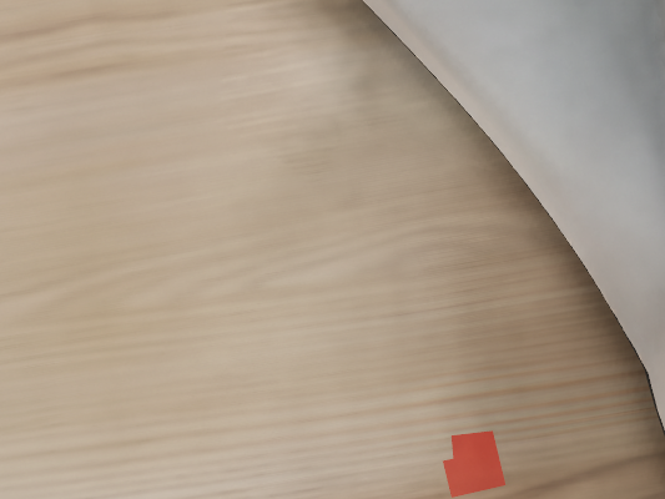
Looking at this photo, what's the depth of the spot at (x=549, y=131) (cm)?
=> About 26.5 cm from the camera.
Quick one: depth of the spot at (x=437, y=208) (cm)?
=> That's 30.1 cm.
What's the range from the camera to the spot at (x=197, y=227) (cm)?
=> About 29.9 cm.
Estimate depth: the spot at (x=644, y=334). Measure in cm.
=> Close to 27.6 cm.
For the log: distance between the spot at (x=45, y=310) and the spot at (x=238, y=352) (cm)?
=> approx 6.9 cm
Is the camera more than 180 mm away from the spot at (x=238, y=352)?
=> yes
